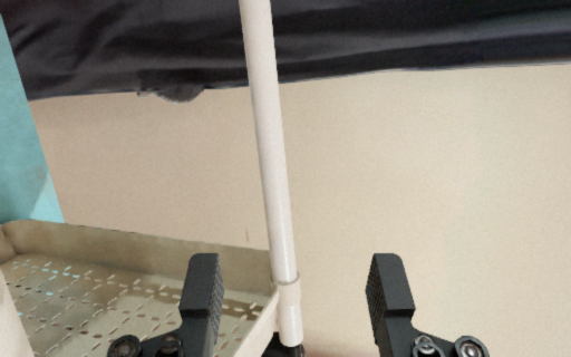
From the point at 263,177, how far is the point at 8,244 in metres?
0.381

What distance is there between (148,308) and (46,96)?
2.398 feet

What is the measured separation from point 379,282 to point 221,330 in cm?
23.8

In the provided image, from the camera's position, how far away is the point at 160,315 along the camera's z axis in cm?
33.3

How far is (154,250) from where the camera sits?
0.391 metres

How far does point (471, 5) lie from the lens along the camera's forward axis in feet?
2.024

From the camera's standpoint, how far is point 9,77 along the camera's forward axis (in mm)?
472

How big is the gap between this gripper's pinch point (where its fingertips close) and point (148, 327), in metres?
0.255

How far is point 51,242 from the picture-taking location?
45.4cm

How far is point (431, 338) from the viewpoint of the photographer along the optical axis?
9.1 centimetres

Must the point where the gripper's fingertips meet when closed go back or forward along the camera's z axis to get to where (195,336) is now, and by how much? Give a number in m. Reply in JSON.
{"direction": "back", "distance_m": 0.018}

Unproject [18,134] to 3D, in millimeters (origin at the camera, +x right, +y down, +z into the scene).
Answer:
(-339, -56, 485)

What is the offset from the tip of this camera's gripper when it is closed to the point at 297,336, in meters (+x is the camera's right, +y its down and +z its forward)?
(0.006, 0.096, 0.194)

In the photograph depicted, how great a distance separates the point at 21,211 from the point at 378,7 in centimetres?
63.4

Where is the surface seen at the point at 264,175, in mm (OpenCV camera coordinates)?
(-14, -2, 263)

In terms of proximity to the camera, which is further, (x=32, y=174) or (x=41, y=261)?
(x=32, y=174)

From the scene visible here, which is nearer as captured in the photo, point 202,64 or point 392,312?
point 392,312

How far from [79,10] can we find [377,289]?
0.890 m

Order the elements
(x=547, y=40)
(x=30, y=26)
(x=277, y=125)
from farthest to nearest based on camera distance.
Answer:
(x=30, y=26)
(x=547, y=40)
(x=277, y=125)

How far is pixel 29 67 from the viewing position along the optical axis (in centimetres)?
81.2

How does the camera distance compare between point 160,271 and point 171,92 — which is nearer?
point 160,271

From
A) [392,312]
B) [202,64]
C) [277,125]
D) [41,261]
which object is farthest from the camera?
[202,64]

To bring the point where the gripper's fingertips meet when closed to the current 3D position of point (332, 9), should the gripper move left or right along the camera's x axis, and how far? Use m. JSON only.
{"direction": "right", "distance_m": 0.083}

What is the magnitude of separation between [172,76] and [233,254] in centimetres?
52.5

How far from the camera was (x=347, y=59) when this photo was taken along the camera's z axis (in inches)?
25.93

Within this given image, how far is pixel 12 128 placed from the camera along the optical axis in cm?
47.8

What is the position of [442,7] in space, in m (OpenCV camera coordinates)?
(0.261, -0.285, 0.636)
